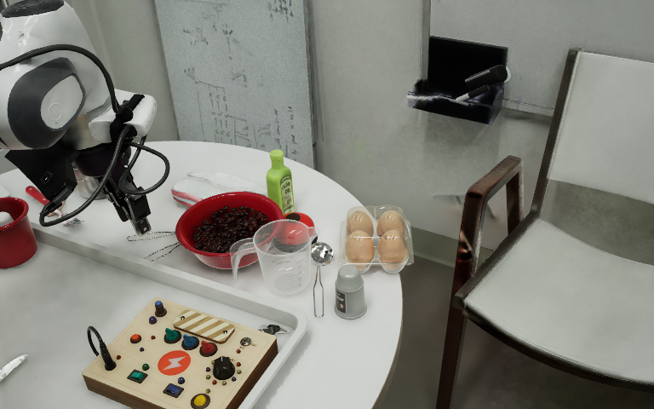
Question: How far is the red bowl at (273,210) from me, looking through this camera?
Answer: 1.05 m

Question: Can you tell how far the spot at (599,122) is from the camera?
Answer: 1.52 m

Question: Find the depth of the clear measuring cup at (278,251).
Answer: 0.99 m

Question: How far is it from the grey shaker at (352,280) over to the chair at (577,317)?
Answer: 0.69 m

